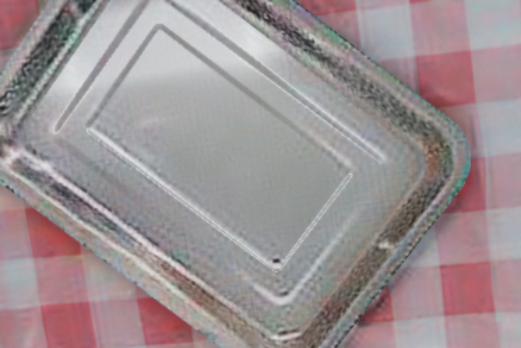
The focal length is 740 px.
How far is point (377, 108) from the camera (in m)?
0.434
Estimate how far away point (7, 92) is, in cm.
43.3
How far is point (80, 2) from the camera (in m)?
0.430
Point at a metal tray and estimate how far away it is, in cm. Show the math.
Location: (247, 63)
Opposite edges: (42, 12), (392, 275)
Apparent size = √((392 − 42)² + (275 − 12)²) = 438 px
Physical size ≈ 25.3 cm
Distance = focal length × physical size ÷ apparent size = 740 × 25.3 ÷ 438 = 42.7 cm
